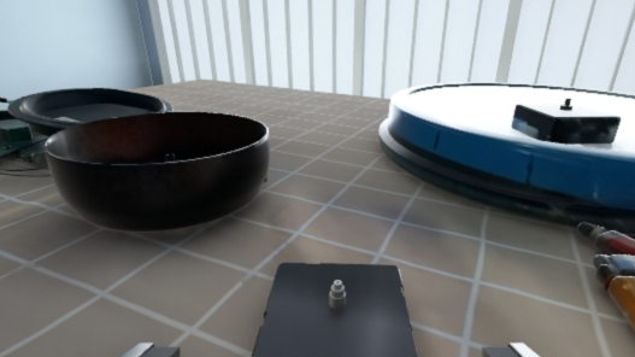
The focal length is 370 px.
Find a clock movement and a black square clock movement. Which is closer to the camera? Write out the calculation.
Clock movement: pixel (597, 129), depth ≈ 25.5 cm
Black square clock movement: pixel (331, 311), depth ≈ 14.2 cm
Compare the depths: 14.2 < 25.5
Closer: black square clock movement
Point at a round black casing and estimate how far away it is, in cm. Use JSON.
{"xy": [147, 191], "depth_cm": 19.6}
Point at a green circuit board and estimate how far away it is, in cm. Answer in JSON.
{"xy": [12, 145], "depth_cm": 34.9}
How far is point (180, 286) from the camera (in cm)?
17.8
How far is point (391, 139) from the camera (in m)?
0.362
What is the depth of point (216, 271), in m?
0.189
